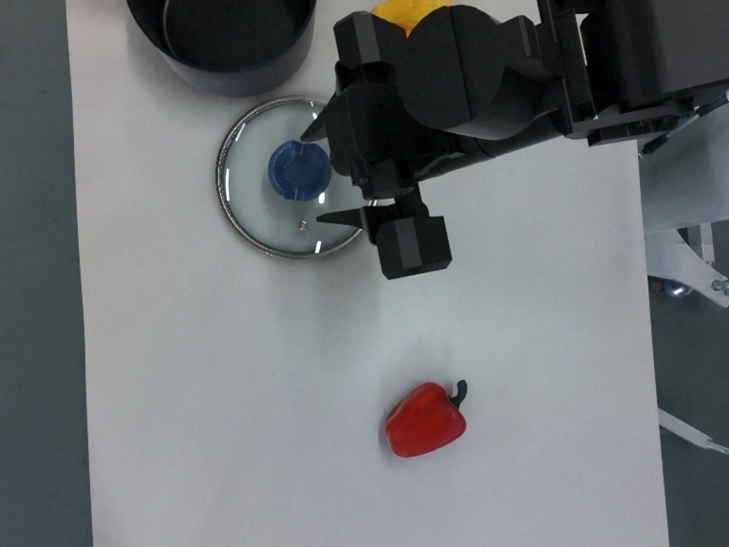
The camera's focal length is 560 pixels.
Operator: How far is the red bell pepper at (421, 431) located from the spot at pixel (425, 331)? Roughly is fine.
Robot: About 0.11 metres
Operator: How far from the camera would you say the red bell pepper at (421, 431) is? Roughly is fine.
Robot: About 0.53 metres
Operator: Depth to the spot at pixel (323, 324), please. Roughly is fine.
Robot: About 0.58 metres
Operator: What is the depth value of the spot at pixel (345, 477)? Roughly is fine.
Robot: About 0.58 metres
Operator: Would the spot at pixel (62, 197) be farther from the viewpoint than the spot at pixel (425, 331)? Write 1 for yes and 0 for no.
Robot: 1
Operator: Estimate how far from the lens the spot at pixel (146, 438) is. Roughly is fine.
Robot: About 0.57 metres
